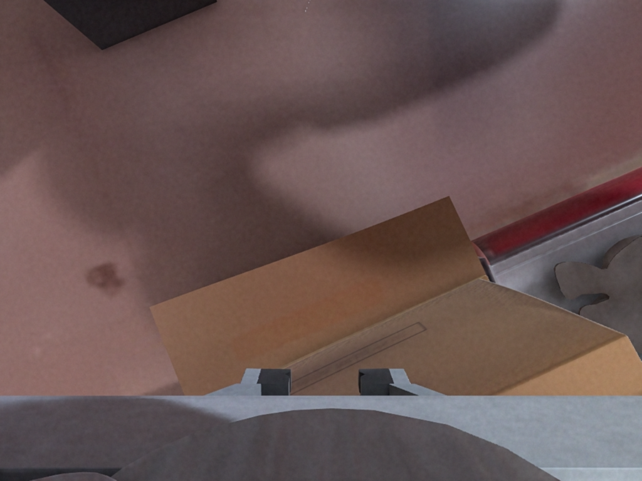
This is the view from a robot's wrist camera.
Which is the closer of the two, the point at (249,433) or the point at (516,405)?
the point at (249,433)
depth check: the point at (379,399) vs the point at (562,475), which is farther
the point at (379,399)
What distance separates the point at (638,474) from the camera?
11 cm
